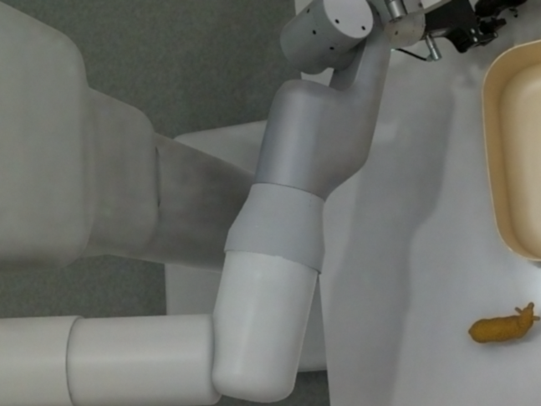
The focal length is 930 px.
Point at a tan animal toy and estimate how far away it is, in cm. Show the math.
Pixel: (479, 328)
Edge pixels: (472, 338), (537, 316)
Apparent size = √((537 - 472)² + (338 - 316)²) = 69 px
Real size ≈ 8.1 cm
Depth = focal length × real size / apparent size = 930 × 8.1 / 69 = 109.2 cm
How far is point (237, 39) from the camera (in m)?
2.104
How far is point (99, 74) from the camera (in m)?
2.221
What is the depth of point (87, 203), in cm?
96.9
